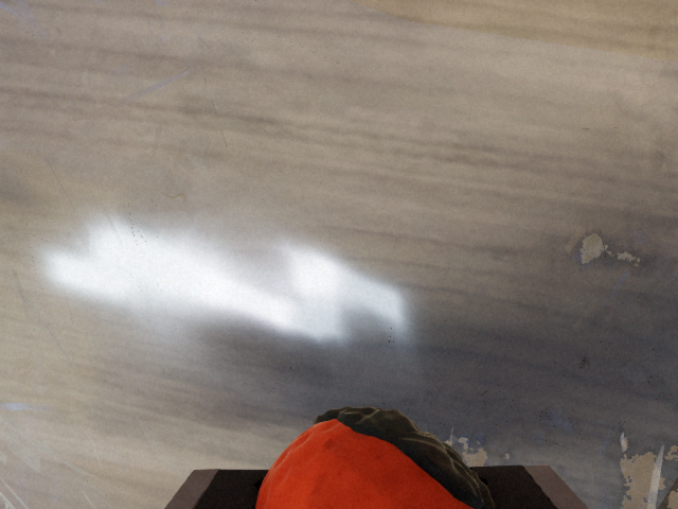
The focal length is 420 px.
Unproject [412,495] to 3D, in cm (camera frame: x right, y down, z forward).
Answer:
(1.1, 3.4, 6.0)

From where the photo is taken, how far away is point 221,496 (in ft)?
0.234

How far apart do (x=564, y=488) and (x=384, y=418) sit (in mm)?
32

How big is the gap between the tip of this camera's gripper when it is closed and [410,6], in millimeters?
146

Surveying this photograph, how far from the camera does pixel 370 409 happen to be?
7.6 centimetres

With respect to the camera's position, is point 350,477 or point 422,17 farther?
point 422,17

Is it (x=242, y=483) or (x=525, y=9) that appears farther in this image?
(x=525, y=9)

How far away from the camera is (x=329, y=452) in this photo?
0.219 feet

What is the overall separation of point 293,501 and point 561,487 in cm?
4.5

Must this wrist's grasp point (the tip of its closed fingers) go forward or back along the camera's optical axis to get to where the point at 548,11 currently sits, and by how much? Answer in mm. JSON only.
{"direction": "forward", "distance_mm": 56}

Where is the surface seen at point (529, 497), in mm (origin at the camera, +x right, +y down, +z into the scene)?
(31, 39, 68)

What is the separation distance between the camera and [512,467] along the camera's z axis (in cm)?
7.8

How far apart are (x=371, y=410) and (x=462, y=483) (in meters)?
0.019

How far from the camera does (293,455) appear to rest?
7.0cm

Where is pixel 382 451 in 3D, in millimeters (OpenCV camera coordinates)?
(7, 31, 66)

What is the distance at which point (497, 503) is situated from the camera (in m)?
0.067

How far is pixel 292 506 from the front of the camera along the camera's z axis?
6.2 cm

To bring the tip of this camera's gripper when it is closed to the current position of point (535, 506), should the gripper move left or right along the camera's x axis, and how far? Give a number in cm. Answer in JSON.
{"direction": "right", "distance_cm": 2.5}

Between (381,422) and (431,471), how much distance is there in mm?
11

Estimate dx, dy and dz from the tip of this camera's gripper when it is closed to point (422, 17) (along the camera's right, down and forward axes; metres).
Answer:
(0.022, -0.129, 0.058)

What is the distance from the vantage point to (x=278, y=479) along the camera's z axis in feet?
0.224

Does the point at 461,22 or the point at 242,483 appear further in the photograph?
the point at 461,22

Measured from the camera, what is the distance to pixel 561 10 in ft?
0.459
